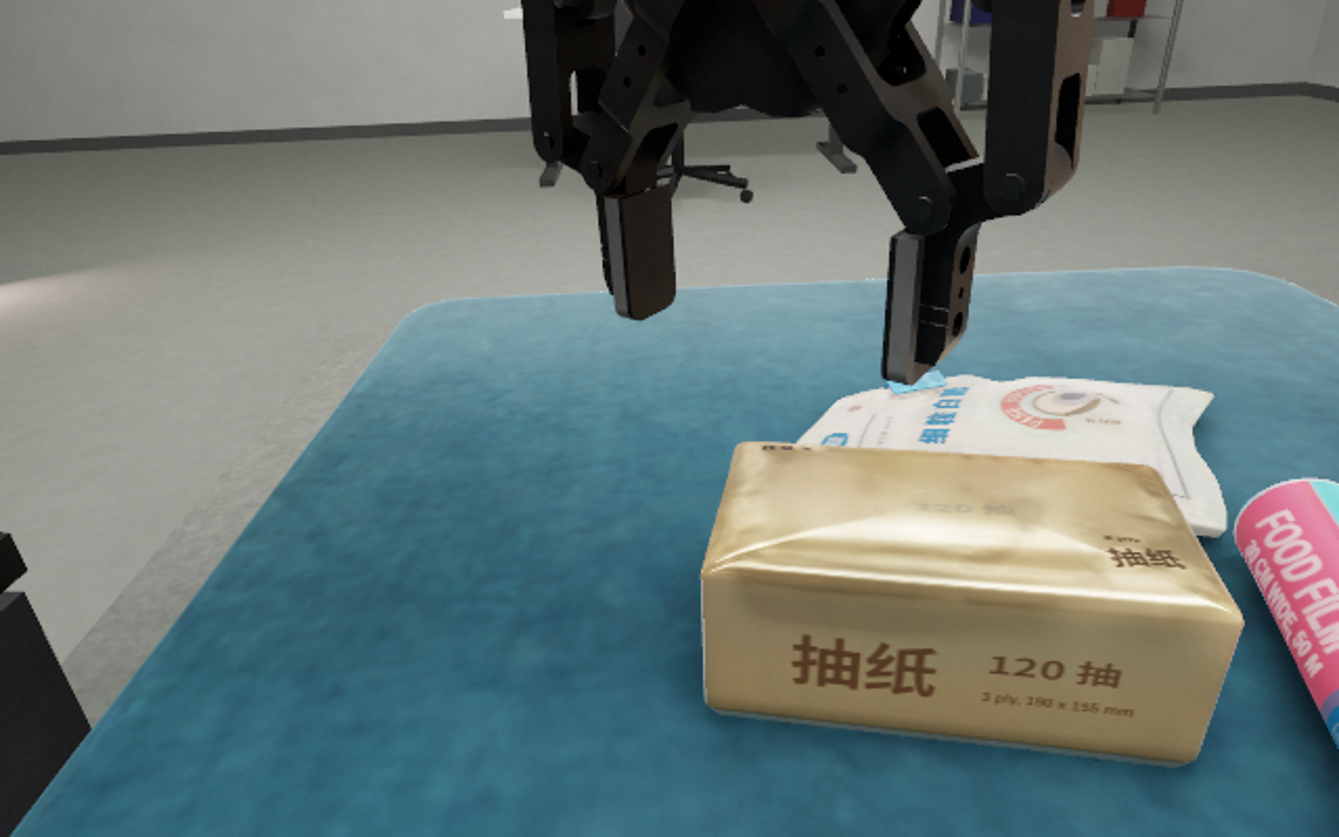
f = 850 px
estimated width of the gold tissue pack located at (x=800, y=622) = 10.3 cm
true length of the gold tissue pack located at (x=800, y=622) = 15.9 cm
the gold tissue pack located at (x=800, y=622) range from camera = 27.7 cm
